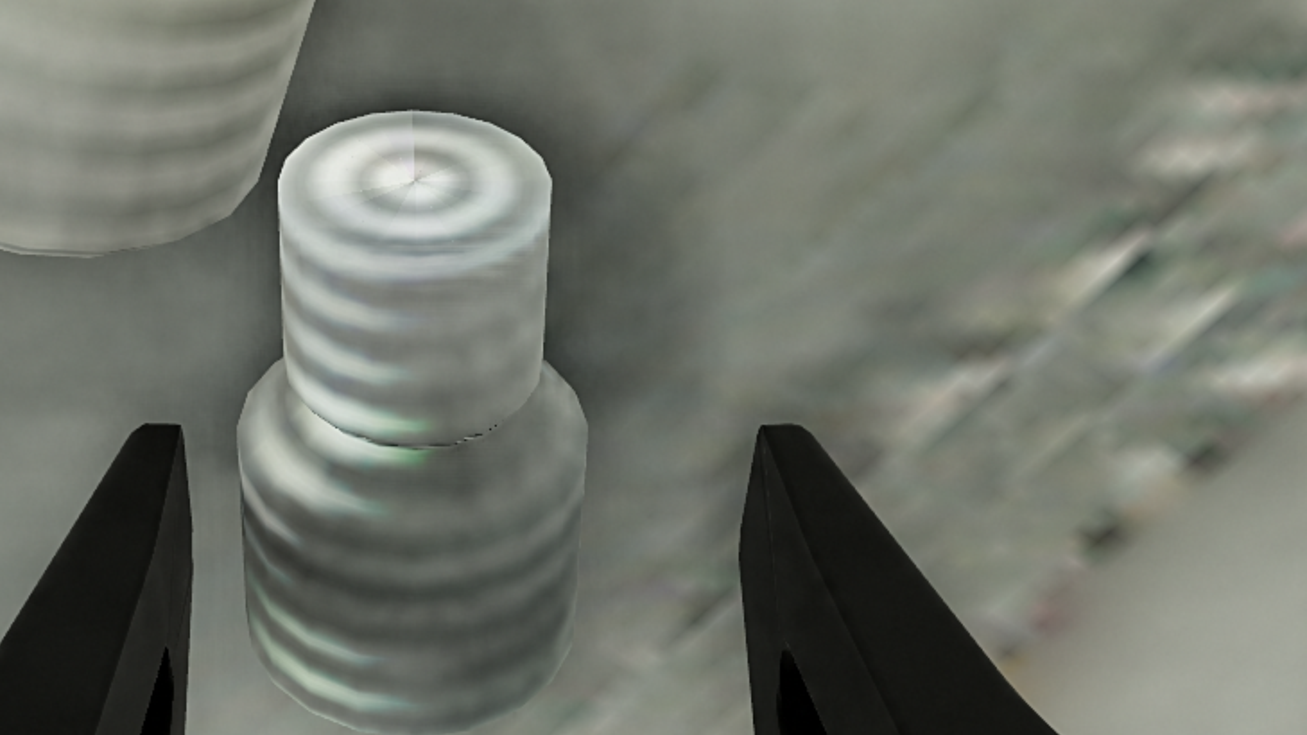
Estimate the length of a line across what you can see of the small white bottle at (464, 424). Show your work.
Actual size ~ 2.4 cm
Edges: (238, 424), (588, 424)
Size in the image = 588 - 238 = 350 px
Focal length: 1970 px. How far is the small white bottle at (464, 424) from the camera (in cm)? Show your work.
Distance from the camera = focal length * actual size / size in the image = 1970 * 2.4 / 350 = 13.5 cm
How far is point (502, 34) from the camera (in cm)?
13.3
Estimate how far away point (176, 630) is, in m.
0.132
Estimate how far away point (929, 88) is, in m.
0.136
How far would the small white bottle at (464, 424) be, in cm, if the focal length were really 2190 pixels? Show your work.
Distance from the camera = focal length * actual size / size in the image = 2190 * 2.4 / 350 = 15.0 cm
